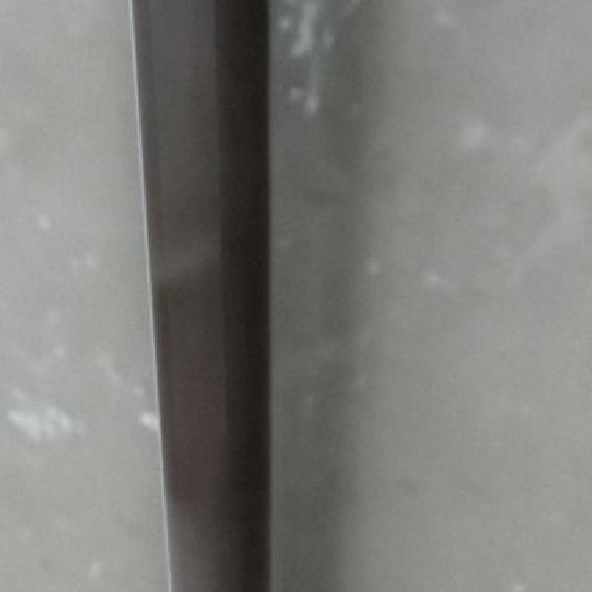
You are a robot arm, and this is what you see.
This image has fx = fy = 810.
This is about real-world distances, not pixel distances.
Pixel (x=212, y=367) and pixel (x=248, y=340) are 7 mm apart.
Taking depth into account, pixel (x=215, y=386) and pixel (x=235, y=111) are 41 mm apart.
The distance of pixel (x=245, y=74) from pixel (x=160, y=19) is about 13 mm.
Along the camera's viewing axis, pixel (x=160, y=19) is 101 mm out.
